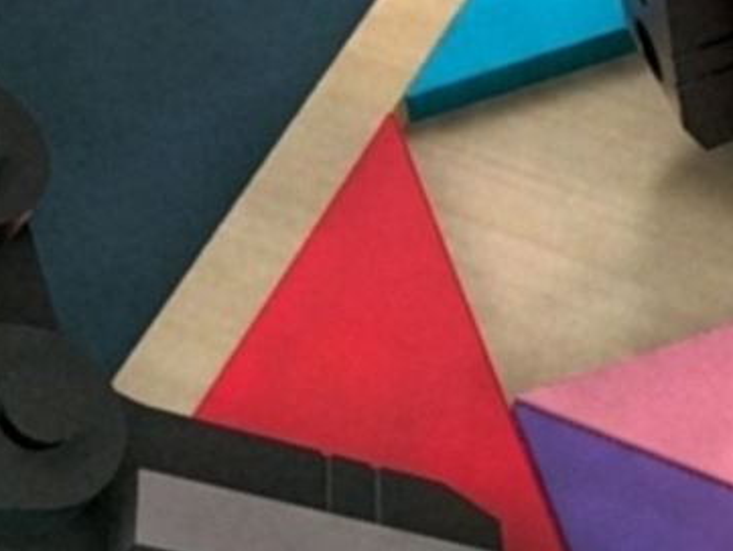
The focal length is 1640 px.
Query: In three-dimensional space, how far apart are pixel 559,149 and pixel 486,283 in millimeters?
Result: 18
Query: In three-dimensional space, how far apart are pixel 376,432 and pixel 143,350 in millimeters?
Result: 24
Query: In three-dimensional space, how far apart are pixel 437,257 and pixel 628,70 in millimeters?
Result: 33
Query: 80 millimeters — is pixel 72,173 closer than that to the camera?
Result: No.
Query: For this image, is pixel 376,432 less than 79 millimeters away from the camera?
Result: No.
